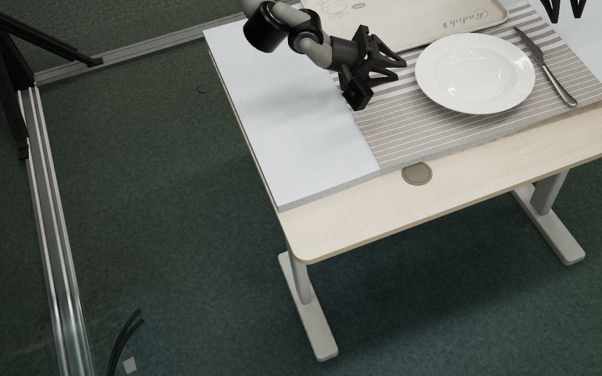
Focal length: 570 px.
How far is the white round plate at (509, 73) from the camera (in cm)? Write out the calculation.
Real span ≈ 21.0 cm
Edge pixels: (415, 68), (534, 79)
Span in the image = √((534 - 415)² + (79 - 68)²) = 120 px
Distance from the camera = focal length × real span / span in the image = 570 × 21.0 / 120 = 99.8 cm
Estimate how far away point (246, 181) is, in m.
1.797
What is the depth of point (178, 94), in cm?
205.5
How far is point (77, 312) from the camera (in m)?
1.556
